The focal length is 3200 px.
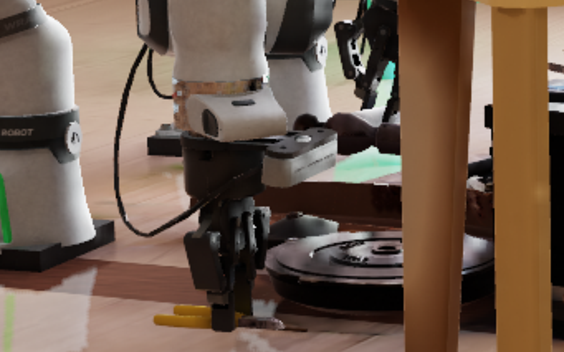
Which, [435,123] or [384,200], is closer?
[435,123]

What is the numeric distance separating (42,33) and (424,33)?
2.793 feet

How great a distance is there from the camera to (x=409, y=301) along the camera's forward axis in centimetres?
260.4

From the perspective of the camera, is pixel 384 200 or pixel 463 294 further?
pixel 384 200

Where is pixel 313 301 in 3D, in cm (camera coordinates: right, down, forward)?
(3.0, 12.1, 307.5)

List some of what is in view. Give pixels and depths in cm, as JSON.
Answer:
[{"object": "yellow handled pliers", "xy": [186, 319], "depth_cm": 295.0}, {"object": "clutch disc", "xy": [333, 258], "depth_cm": 313.4}]

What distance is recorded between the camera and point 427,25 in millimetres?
2554

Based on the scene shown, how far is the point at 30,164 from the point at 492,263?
534mm

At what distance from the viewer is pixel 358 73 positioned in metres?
3.239

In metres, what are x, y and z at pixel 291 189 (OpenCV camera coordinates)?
(0.011, 0.014, 3.408)

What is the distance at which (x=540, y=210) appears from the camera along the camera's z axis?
7.711ft

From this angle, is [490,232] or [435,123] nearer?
[435,123]

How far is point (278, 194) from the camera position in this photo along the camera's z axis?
11.207 feet

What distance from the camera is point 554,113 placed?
10.302 ft

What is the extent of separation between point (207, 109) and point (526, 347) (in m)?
0.582

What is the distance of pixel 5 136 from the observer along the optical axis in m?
3.335

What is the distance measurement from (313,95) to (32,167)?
0.687 meters

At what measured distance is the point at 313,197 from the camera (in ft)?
11.126
